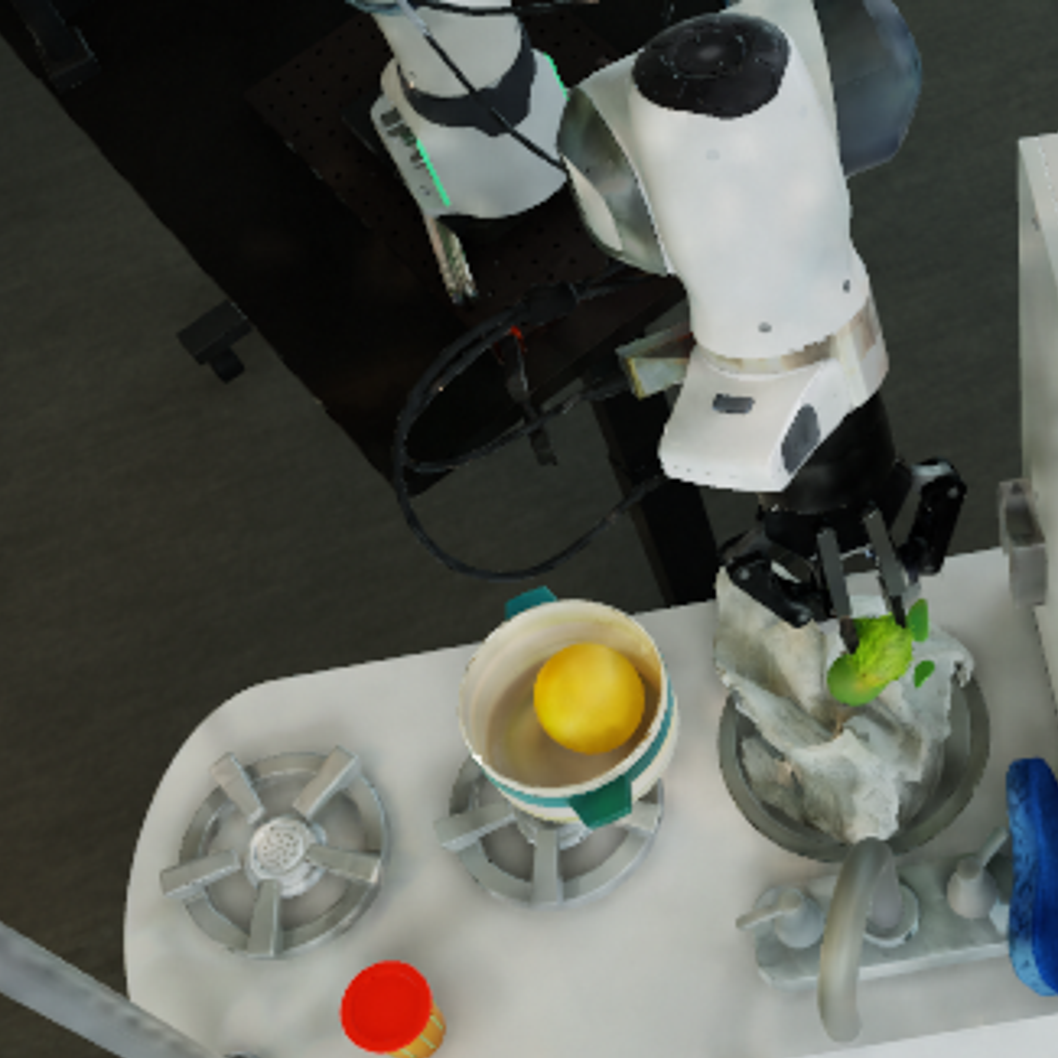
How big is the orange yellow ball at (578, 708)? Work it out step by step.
Real size ≈ 6.4 cm
Opposite edges: (550, 737), (628, 659)
Size in pixels = sqrt((628 - 550)^2 + (737 - 659)^2) = 110 px
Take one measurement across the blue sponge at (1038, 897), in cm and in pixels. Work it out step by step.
Real size ≈ 13.0 cm
Opposite edges: (1038, 759), (1038, 996)
Size in pixels = 996 - 759 = 237 px
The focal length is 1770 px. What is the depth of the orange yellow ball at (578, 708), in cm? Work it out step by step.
Distance = focal length * real size / size in pixels = 1770 * 6.4 / 110 = 103.0 cm
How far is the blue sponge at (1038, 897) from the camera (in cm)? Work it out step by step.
Distance = focal length * real size / size in pixels = 1770 * 13.0 / 237 = 97.1 cm
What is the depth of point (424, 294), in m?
1.67
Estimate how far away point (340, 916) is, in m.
1.05
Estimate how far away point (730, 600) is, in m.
1.12
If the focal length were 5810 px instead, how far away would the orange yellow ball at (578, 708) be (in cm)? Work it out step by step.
Distance = focal length * real size / size in pixels = 5810 * 6.4 / 110 = 338.0 cm
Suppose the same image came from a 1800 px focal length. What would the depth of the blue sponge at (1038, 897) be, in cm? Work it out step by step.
Distance = focal length * real size / size in pixels = 1800 * 13.0 / 237 = 98.7 cm
